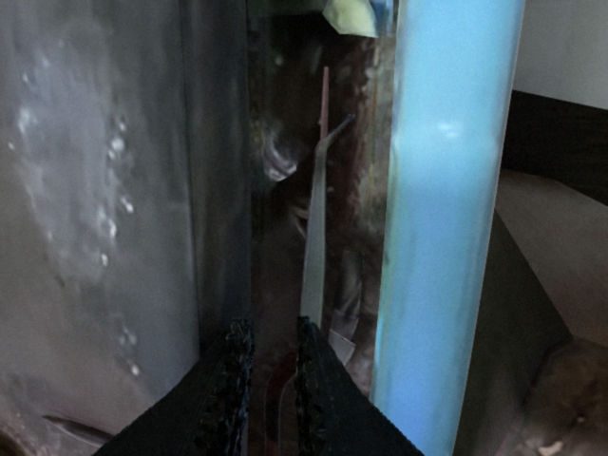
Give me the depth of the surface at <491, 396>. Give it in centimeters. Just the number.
15.7
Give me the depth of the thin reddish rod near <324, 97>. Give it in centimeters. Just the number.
14.1
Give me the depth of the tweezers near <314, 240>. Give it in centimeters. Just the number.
15.0
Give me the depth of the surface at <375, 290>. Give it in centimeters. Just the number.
15.8
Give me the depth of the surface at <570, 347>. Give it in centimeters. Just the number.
11.5
